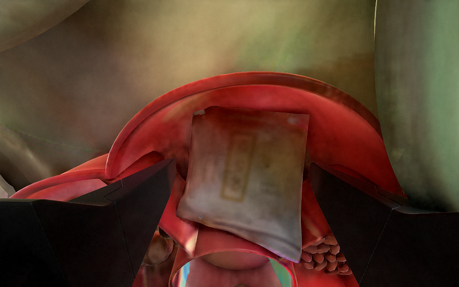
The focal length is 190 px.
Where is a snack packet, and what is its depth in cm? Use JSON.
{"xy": [253, 158], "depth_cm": 11.0}
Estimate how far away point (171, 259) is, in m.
0.17
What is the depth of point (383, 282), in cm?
6.5
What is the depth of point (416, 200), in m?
0.06
